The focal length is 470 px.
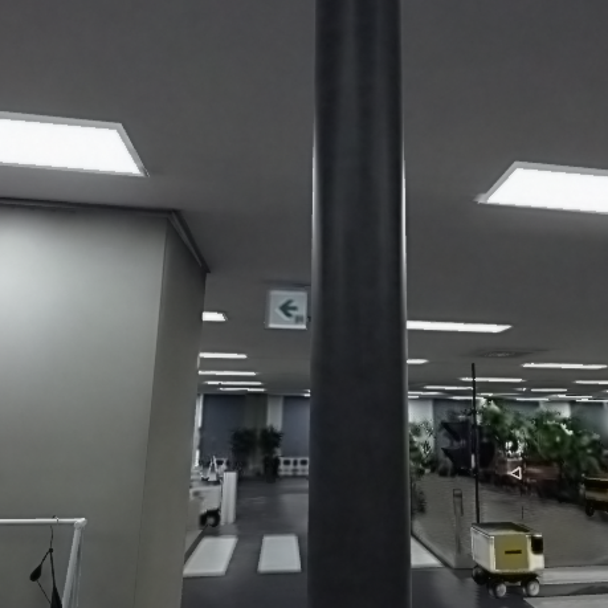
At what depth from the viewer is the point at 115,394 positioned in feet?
5.900

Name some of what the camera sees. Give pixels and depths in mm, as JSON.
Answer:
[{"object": "dark grey pole", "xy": [351, 535], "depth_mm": 72}]

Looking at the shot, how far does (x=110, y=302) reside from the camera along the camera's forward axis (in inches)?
73.94

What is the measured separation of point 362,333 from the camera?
79 millimetres

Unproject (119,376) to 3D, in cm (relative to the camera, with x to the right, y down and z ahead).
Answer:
(-66.9, 27.2, 181.3)

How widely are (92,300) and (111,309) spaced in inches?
3.20

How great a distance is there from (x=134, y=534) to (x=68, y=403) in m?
0.524

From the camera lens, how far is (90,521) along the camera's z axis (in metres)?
1.695

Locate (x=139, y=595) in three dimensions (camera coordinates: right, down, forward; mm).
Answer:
(-572, 1031, 1688)

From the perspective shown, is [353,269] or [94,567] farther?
[94,567]

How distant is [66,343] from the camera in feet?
6.033

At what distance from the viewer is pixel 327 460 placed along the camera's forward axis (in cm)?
7.7

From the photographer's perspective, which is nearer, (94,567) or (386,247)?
(386,247)

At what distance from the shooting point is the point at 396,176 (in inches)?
3.43

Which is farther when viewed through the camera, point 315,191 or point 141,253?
point 141,253

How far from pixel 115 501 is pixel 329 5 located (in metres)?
1.903

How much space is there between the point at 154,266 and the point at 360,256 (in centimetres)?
192.7

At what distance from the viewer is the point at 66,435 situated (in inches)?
69.38
